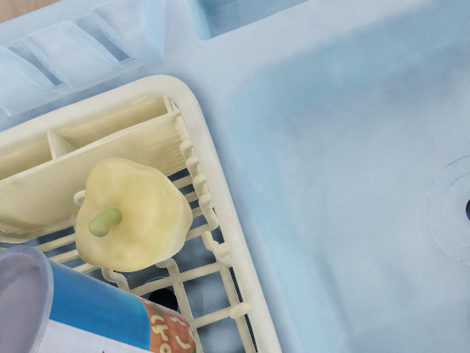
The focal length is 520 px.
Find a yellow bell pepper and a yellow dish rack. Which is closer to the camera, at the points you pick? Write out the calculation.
Yellow bell pepper: at (139, 209), depth ≈ 20.5 cm
Yellow dish rack: at (40, 174), depth ≈ 23.1 cm
Depths: 20.5 < 23.1
Closer to the camera: yellow bell pepper
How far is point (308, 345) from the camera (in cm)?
22.3
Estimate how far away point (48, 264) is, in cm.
18.9
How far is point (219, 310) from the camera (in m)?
0.274
